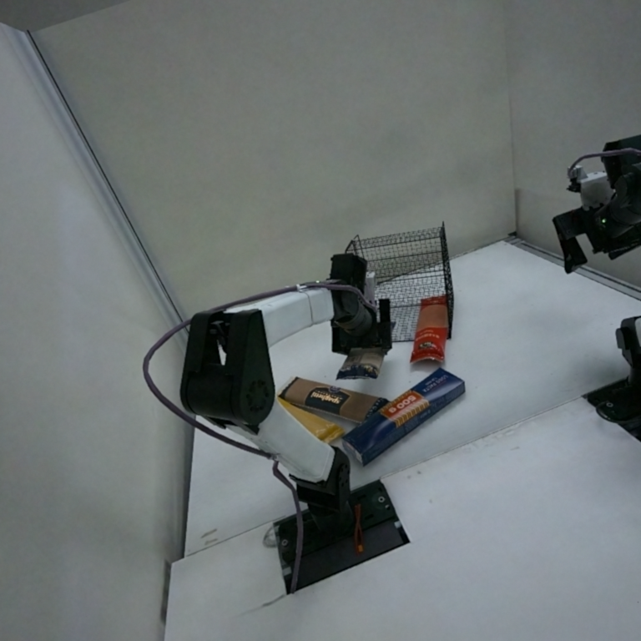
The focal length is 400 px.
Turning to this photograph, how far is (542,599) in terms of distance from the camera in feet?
1.674

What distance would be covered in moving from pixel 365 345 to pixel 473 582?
0.405 meters

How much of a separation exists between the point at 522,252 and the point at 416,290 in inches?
14.23

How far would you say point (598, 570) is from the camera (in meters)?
0.519

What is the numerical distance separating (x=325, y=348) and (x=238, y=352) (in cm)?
72.5

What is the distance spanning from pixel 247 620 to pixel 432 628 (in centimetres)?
26.7

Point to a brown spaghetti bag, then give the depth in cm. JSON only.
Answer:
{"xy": [310, 391], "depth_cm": 94.7}

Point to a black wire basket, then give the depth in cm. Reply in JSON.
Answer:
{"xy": [451, 300], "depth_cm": 112.0}

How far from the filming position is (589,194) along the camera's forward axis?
2.424 ft

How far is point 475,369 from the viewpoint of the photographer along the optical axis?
899 millimetres

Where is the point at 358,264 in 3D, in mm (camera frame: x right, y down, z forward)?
(67, -99, 703)

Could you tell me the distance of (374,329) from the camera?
0.771 meters

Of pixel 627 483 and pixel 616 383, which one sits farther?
pixel 616 383

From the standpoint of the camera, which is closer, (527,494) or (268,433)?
(268,433)

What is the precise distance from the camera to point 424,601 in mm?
546

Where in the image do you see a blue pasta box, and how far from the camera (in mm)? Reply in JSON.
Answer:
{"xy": [384, 421], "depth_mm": 790}

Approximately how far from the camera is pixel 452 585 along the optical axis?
552 mm

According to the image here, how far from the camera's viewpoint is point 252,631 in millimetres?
576

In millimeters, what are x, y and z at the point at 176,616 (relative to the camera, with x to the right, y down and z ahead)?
(-225, 463, 626)

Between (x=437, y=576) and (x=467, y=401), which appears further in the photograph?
(x=467, y=401)
